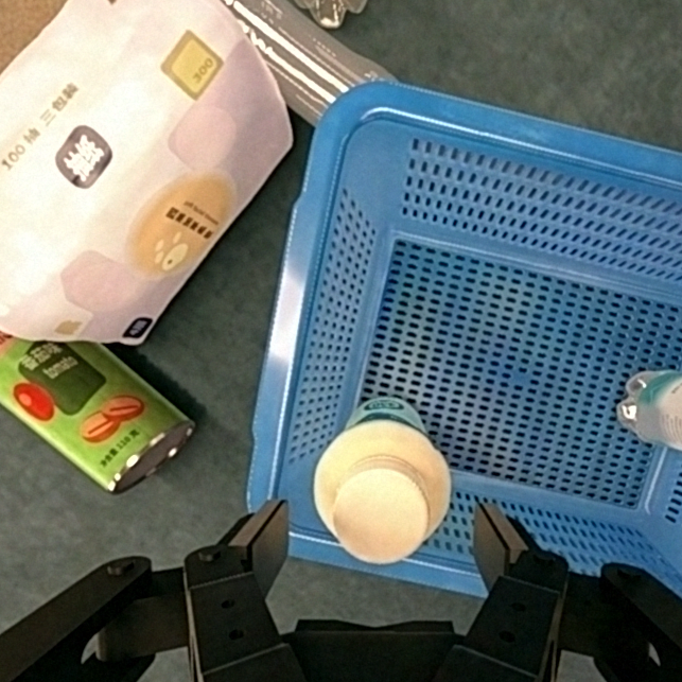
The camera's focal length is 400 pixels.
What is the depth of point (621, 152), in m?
0.209
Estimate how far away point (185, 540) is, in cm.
33.6
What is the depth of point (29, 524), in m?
0.332
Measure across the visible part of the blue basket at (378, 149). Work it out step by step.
Real span ≈ 25.9 cm
Opposite edges: (535, 535), (633, 141)
Span in the image = √((633 - 535)² + (535 - 141)²) = 406 px
